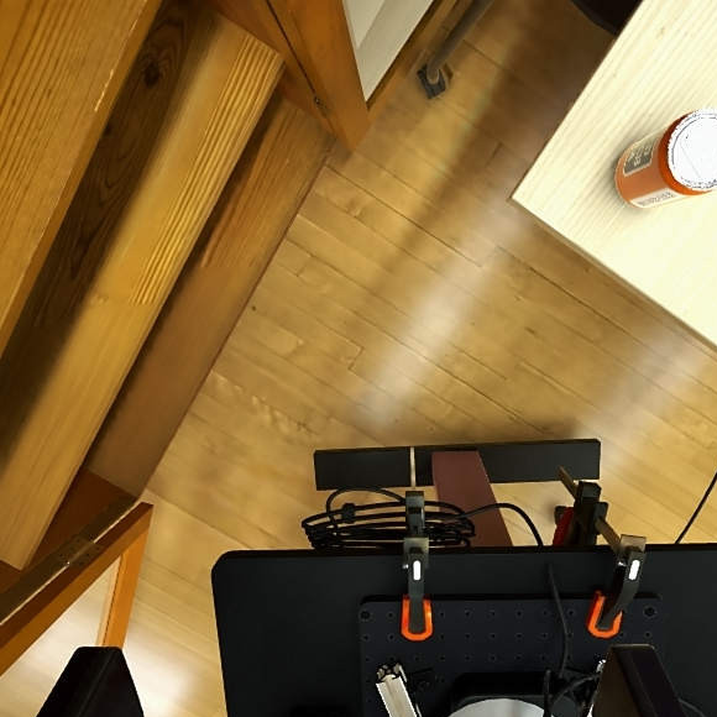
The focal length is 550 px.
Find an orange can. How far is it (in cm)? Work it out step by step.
Location: (680, 166)
Opposite edges: (661, 127), (701, 195)
Size in the image = sqrt((701 - 661)^2 + (195 - 127)^2) = 79 px
Actual size: about 5.9 cm
Distance = focal length * actual size / size in the image = 550 * 5.9 / 79 = 41.1 cm
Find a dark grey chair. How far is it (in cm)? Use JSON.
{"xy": [432, 77], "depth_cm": 102.0}
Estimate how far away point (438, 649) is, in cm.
54.9
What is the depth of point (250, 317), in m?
1.228
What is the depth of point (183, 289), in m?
1.085
